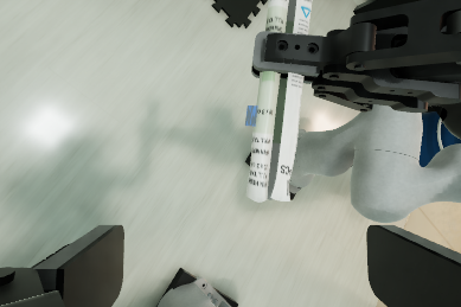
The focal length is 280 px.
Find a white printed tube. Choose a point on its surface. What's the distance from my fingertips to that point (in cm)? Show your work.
Where the fingertips would meet: at (244, 251), depth ≈ 9.7 cm
White printed tube: at (277, 123), depth ≈ 16.9 cm
Ahead = object depth - fingertip depth = 16.9 - 9.7 = 7.2 cm
Right of the fingertips ≈ 2.8 cm
Down from the fingertips ≈ -4.5 cm
Straight-line distance = √(ahead² + right² + down²) = √(7.2² + 2.8² + (-4.5)²) = 8.9 cm
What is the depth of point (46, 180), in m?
0.591
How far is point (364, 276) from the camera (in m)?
1.062
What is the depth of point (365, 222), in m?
1.078
